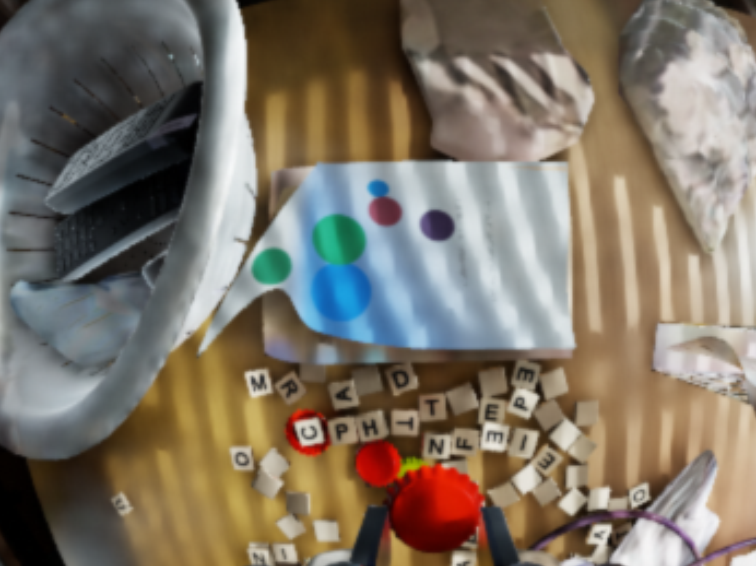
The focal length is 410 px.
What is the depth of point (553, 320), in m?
0.24
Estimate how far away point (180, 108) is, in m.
0.17
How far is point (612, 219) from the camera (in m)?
0.28
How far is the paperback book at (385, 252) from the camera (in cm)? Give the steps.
True span ≈ 12.8 cm
Edge pixels: (385, 162), (385, 362)
Span in the image = 362 - 162 = 200 px
Depth = focal length · true span / span in the image = 410 · 12.8 / 200 = 26.2 cm
